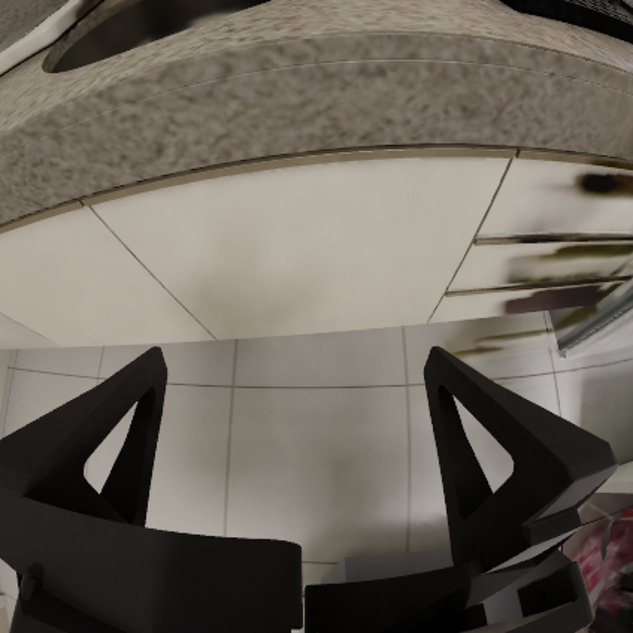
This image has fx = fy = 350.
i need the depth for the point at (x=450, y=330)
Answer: 102.9 cm.
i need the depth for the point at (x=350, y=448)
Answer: 92.3 cm.
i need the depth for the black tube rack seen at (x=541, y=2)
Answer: 16.3 cm.
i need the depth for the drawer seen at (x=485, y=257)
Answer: 42.2 cm.
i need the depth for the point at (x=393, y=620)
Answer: 6.7 cm.
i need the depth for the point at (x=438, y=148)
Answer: 24.9 cm.
